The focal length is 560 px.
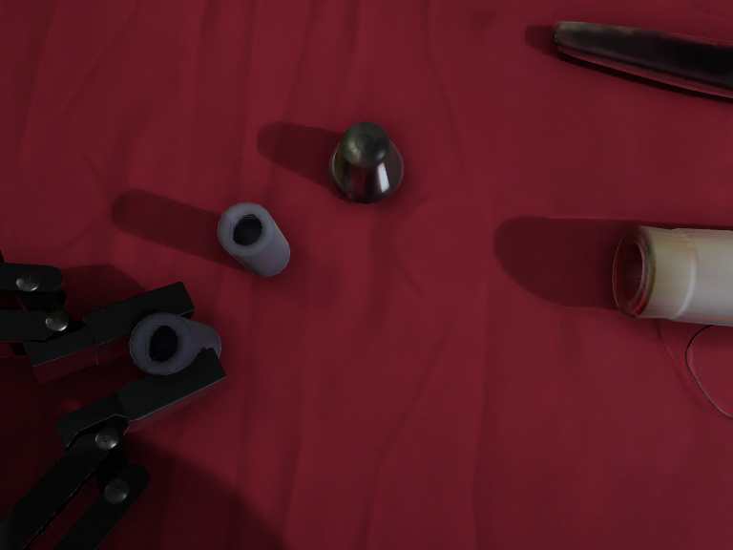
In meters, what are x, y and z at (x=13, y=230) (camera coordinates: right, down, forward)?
(-0.093, -0.012, 0.148)

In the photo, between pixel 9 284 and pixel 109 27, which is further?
pixel 109 27

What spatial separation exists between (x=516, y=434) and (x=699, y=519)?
0.046 metres

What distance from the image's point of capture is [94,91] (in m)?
0.155

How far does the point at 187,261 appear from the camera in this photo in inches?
5.75

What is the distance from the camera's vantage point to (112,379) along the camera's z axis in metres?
0.141

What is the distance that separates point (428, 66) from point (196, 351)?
0.319 ft

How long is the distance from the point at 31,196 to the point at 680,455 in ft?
0.581

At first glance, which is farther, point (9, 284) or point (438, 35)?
point (438, 35)

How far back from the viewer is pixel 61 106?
0.154 m

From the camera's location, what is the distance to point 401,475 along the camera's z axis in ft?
0.445

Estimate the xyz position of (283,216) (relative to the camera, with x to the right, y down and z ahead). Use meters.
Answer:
(-0.022, -0.015, 0.148)

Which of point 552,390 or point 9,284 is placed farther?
point 552,390

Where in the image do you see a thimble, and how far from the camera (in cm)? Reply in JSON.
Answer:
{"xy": [359, 170], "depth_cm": 13.4}

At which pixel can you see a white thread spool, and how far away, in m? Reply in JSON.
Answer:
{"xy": [692, 259], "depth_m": 0.122}

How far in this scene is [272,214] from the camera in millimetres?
148

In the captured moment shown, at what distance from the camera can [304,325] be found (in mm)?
143

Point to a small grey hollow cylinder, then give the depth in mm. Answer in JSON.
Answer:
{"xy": [169, 339], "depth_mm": 123}

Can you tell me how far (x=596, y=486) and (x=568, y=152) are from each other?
8.4 cm

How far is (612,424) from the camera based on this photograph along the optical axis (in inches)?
5.40
